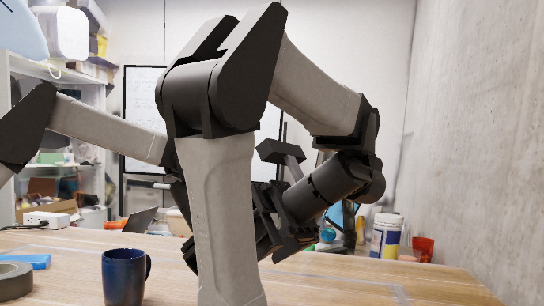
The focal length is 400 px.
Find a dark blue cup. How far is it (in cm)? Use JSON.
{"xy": [120, 271], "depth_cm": 73.2}
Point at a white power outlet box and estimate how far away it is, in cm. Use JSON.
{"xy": [54, 217], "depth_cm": 139.8}
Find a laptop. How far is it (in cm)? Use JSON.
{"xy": [135, 221], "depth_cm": 164.4}
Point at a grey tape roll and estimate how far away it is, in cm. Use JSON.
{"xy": [6, 283], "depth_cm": 77.4}
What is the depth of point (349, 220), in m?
1.52
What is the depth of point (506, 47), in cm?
106.6
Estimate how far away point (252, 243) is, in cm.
41.5
